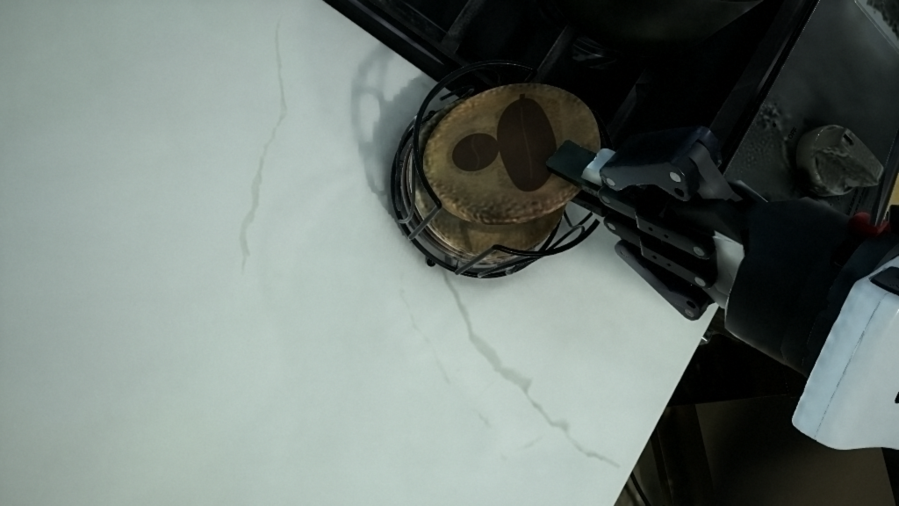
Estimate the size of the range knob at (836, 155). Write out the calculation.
Real size ≈ 5.0 cm
Edges: (828, 125), (847, 193)
Apparent size = √((847 − 828)² + (193 − 125)²) = 71 px
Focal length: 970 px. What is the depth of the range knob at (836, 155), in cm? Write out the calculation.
Distance = focal length × real size / apparent size = 970 × 5.0 / 71 = 68.3 cm
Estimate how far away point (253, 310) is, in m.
0.575
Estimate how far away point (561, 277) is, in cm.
63.0
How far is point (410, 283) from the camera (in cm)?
60.3
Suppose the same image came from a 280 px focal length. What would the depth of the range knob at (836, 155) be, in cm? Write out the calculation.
Distance = focal length × real size / apparent size = 280 × 5.0 / 71 = 19.7 cm
